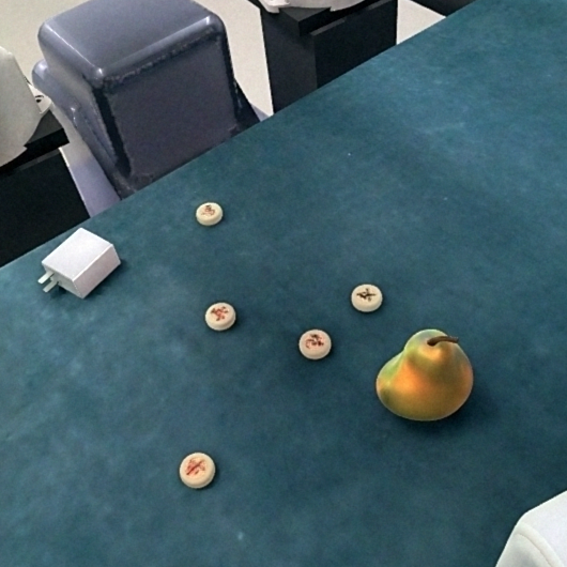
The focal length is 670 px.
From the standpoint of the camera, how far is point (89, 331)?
608 millimetres

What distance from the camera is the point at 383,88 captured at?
0.797 m

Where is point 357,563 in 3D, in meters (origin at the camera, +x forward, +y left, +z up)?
(0.454, -0.051, -0.191)

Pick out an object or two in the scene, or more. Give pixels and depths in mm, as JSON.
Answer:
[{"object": "small cream disc", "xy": [203, 469], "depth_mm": 500}, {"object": "white charger", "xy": [77, 257], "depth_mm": 630}, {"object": "pear", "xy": [418, 378], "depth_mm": 467}]

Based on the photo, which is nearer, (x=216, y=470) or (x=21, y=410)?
(x=216, y=470)

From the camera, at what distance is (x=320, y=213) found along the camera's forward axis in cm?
67.5

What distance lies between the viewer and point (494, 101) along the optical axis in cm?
76.1

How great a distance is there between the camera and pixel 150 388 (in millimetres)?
562

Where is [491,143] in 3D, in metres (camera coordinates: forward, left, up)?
(0.715, -0.218, 0.146)

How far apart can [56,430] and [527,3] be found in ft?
2.528

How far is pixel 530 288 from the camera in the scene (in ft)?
1.929

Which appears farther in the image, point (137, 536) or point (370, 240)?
point (370, 240)

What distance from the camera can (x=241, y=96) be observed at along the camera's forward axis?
1.025 meters

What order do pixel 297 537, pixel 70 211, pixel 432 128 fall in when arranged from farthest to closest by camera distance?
pixel 70 211
pixel 432 128
pixel 297 537

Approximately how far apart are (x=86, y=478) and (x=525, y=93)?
2.007 feet

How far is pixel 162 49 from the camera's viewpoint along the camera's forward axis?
2.845ft

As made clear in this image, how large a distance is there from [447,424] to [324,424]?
0.094m

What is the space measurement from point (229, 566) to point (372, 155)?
44.4 cm
